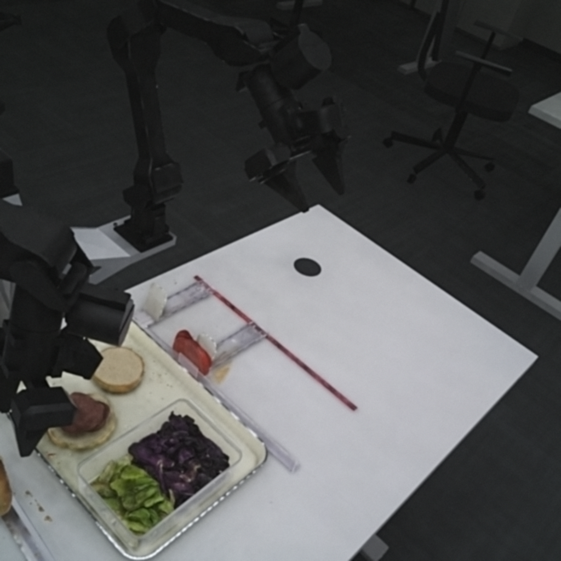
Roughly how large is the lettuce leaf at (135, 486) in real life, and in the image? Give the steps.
Actual size ≈ 6.2 cm
Opposite edges: (122, 467), (149, 506)
Apparent size = √((149 - 122)² + (506 - 467)²) = 47 px
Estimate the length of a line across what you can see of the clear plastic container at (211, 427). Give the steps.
Actual size ≈ 19.5 cm
Opposite edges: (100, 515), (215, 421)
Apparent size = √((215 - 100)² + (515 - 421)²) = 149 px
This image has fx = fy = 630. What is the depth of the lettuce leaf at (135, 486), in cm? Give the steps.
Depth = focal length · actual size / apparent size = 630 · 6.2 / 47 = 83.1 cm
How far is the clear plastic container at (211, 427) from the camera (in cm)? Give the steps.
Depth = focal length · actual size / apparent size = 630 · 19.5 / 149 = 82.4 cm
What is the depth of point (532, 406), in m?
2.224
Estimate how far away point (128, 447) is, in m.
0.882
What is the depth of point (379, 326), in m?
1.226
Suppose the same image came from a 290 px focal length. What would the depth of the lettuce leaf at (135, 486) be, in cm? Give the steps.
Depth = focal length · actual size / apparent size = 290 · 6.2 / 47 = 38.3 cm
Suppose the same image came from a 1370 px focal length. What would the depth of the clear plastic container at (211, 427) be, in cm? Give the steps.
Depth = focal length · actual size / apparent size = 1370 · 19.5 / 149 = 179.3 cm
